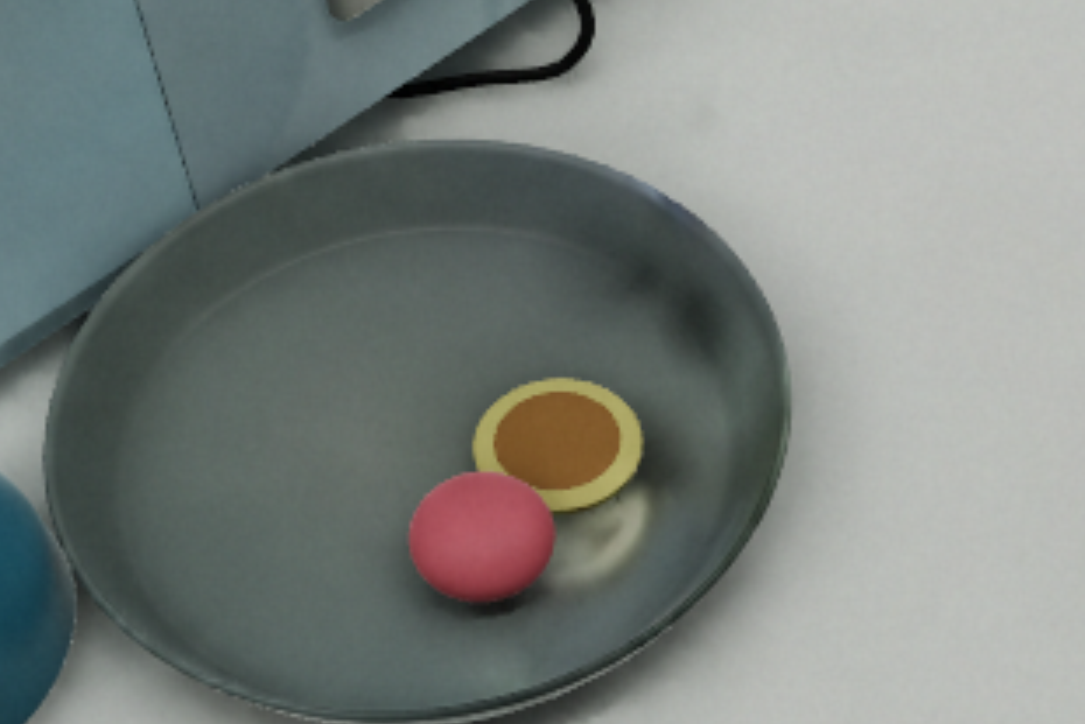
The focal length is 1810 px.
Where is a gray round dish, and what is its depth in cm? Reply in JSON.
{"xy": [239, 449], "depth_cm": 65.1}
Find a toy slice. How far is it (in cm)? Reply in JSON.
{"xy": [547, 421], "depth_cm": 63.0}
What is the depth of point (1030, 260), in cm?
66.3
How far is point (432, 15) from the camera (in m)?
0.726
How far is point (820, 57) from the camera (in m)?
0.754
